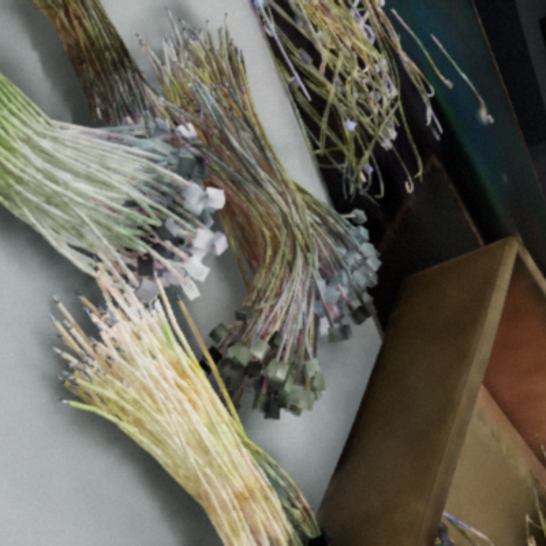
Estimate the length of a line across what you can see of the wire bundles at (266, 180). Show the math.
Real size ≈ 12.0 cm
Edges: (236, 46), (315, 399)
Size in the image = √((315 − 236)² + (399 − 46)²) = 362 px
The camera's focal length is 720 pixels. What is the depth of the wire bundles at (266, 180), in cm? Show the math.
Depth = focal length × real size ÷ size in the image = 720 × 12.0 ÷ 362 = 23.9 cm
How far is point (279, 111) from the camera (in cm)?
30.2
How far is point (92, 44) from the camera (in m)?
0.219
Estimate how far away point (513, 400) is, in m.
0.365
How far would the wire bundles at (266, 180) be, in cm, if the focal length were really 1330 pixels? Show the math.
Depth = focal length × real size ÷ size in the image = 1330 × 12.0 ÷ 362 = 44.1 cm
